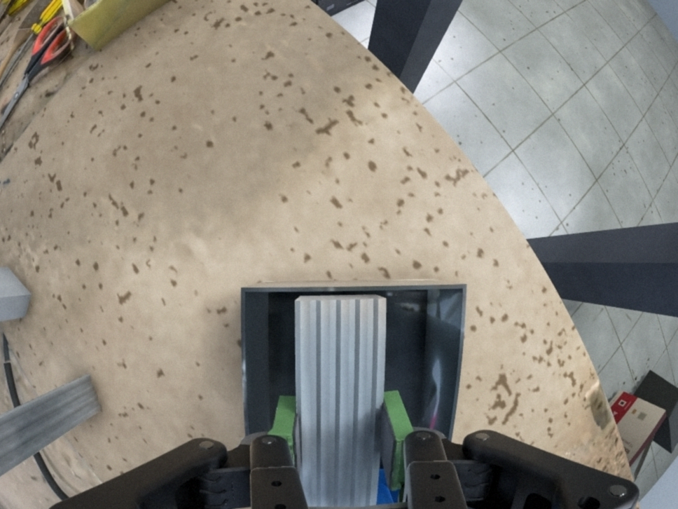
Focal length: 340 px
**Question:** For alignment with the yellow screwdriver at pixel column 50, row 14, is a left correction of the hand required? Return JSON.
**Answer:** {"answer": true}

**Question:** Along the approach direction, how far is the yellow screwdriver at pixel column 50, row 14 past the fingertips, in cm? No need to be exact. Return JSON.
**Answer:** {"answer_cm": 4}

